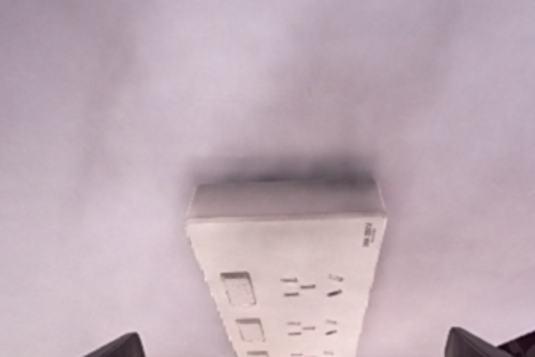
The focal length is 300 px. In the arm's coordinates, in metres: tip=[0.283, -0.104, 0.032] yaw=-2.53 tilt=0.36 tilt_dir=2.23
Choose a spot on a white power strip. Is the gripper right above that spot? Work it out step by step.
White power strip: at (294, 326)
Spot straight below the gripper: (292, 235)
Offset right in the picture ≈ 0.000 m
Offset up in the picture ≈ -0.079 m
Picture right, in the arm's axes = (cos(yaw), sin(yaw)) = (cos(-2.53), sin(-2.53)) = (-0.819, -0.574)
Picture up, in the arm's axes = (-sin(yaw), cos(yaw)) = (0.574, -0.819)
Move = offset right * picture right + offset up * picture up = 0.000 * (-0.819, -0.574) + (-0.079) * (0.574, -0.819) = (-0.045, 0.065) m
Goal = tip + move = (0.283, -0.104) + (-0.045, 0.065) = (0.238, -0.039) m
Length of the move = sqrt((-0.045)^2 + 0.065^2) = 0.079 m
Lined up (within 0.02 m)? 0.079 >= 0.02, so no
